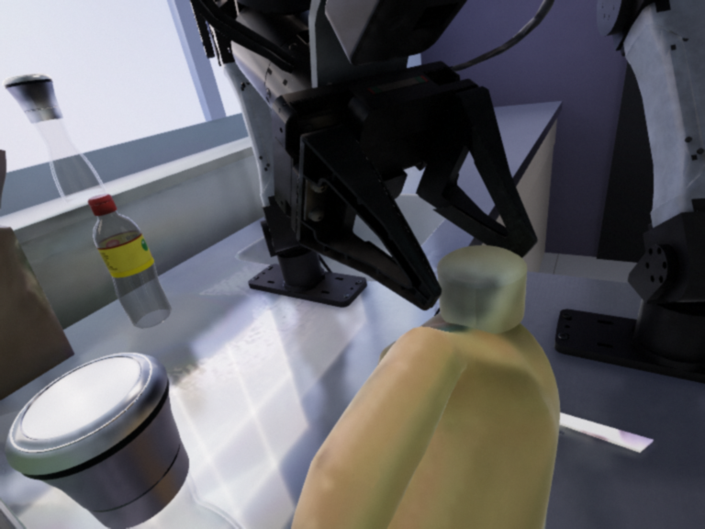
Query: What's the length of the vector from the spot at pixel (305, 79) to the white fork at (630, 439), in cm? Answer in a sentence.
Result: Measured in 3D, the distance from the spot at pixel (305, 79) to the white fork at (630, 439) is 35.8 cm.
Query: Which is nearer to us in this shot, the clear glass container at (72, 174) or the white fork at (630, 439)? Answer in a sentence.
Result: Comparing how far the clear glass container at (72, 174) and the white fork at (630, 439) are from the camera, the nearer is the white fork.
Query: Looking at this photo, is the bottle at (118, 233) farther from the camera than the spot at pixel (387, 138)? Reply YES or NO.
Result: YES.
